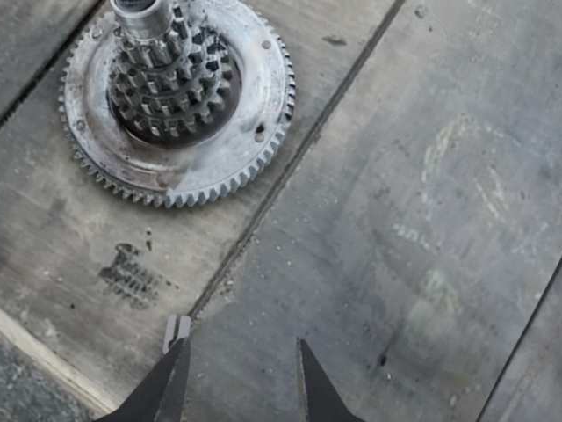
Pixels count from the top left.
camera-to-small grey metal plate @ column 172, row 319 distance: 23.6 cm
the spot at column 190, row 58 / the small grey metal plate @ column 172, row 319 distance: 12.0 cm
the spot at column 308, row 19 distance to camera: 27.7 cm
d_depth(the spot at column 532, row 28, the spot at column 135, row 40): 8.5 cm
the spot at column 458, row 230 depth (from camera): 25.2 cm
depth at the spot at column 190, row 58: 21.5 cm
